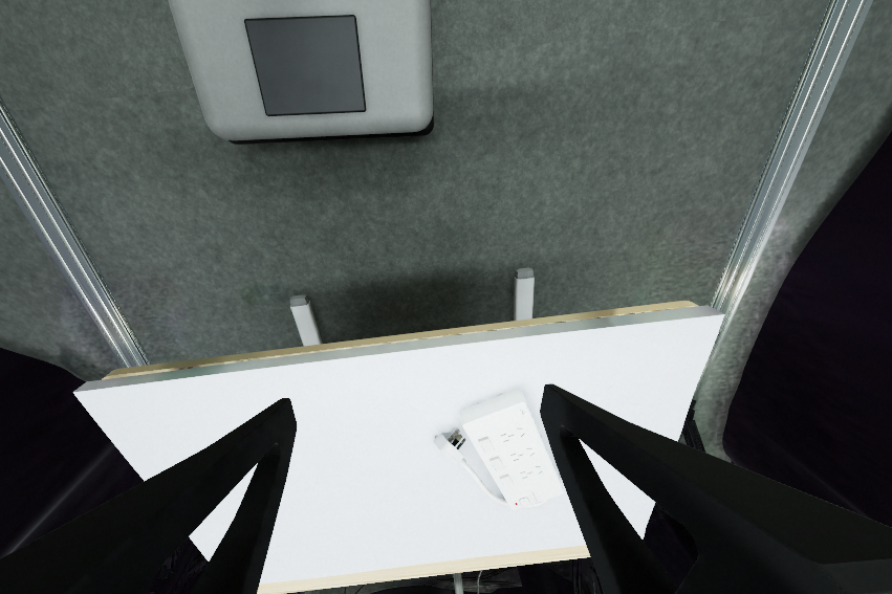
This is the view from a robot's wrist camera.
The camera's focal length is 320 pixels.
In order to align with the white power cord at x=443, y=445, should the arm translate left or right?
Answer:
right
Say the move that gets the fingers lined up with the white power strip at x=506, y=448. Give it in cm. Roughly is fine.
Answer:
13 right, then 29 down
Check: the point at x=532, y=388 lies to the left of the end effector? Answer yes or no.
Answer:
no
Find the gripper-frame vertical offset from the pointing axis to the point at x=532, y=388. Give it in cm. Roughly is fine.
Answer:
20 down
